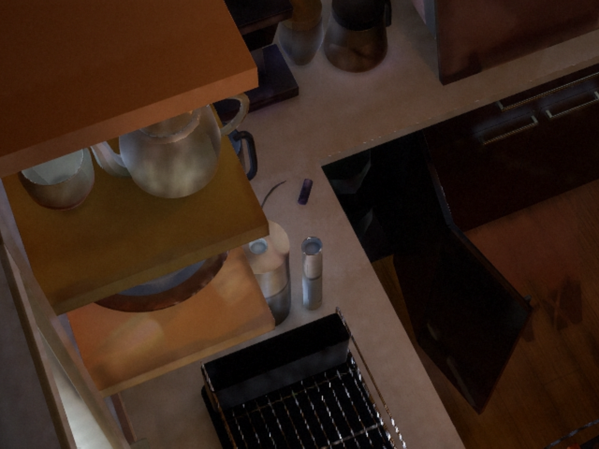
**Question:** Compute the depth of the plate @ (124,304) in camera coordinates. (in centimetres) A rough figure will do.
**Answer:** Roughly 161 cm.

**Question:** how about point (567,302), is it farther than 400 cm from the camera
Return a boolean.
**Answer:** false

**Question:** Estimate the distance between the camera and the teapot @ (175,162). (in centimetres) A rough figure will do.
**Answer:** Its depth is about 129 cm.

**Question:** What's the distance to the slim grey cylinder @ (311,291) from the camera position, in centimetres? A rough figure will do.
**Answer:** The slim grey cylinder @ (311,291) sits about 218 cm away.

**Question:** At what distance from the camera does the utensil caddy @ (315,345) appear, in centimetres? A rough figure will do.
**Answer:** I'd say 217 cm.

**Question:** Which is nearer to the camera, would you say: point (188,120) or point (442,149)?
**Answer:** Point (188,120), by the look of it.

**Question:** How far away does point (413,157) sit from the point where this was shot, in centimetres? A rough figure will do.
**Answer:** I'd say 263 cm.

